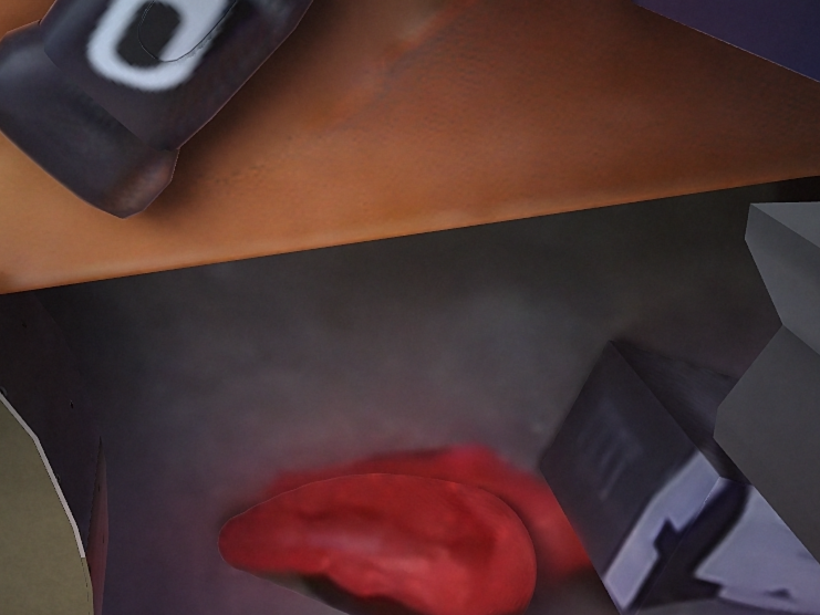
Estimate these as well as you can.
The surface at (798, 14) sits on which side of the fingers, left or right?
Right
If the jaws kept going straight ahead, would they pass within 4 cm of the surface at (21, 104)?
Nope
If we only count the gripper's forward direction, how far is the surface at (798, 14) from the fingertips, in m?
About 0.104 m
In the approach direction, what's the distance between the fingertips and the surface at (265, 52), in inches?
About 7.0 in
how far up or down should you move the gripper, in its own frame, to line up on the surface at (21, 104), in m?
0.015 m down
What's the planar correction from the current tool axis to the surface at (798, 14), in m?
0.098 m right, then 0.013 m up
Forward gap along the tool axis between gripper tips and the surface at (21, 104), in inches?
About 6.8 in
